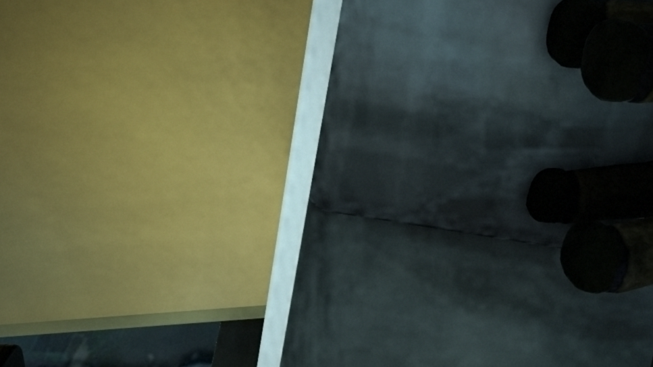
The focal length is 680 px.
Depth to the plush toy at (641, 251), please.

It's roughly 251 millimetres from the lens.

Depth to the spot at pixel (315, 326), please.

It's roughly 240 millimetres from the lens.

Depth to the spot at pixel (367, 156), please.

It's roughly 303 millimetres from the lens.

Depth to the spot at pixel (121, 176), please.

It's roughly 310 millimetres from the lens.

